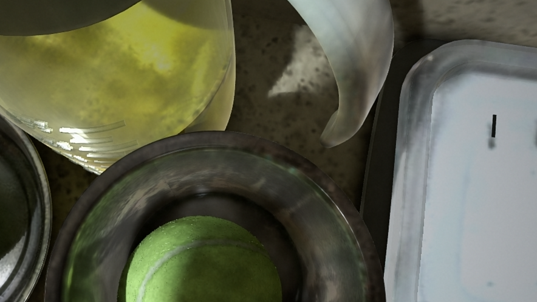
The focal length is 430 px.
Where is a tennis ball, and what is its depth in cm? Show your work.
Pixel: (200, 270)
Edges: (117, 301), (281, 301)
Apparent span = 281 - 117 = 164 px
Real span: about 6.1 cm
Depth = focal length * real span / apparent span = 430 * 6.1 / 164 = 16.0 cm
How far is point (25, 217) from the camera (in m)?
0.208
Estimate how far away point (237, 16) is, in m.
0.231
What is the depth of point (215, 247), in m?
0.154
